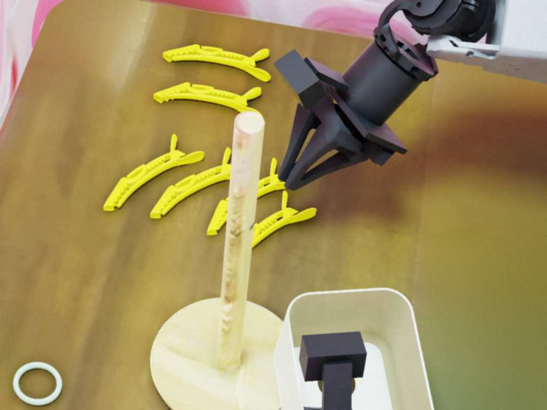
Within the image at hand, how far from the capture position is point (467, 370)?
1.28 m

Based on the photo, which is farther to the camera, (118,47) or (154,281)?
(118,47)

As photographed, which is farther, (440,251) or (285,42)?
(285,42)

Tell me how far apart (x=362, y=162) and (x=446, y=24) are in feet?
0.86

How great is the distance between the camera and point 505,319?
4.320 ft

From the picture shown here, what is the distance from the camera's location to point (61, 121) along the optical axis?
142.1cm

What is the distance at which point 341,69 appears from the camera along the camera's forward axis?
58.69 inches

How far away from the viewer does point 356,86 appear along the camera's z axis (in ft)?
4.03

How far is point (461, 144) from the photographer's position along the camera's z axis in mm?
1441

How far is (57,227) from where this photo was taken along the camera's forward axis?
52.85 inches

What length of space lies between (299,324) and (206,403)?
113 mm

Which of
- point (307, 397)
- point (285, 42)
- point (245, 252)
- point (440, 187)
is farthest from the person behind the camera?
point (285, 42)

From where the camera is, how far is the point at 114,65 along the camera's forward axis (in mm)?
1471

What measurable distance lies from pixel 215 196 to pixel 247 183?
34.6cm

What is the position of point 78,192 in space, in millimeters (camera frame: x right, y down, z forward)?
(-189, -12, 1369)

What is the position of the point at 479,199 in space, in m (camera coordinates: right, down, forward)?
(0.205, -0.005, 1.400)

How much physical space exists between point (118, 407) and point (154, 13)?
1.575 feet
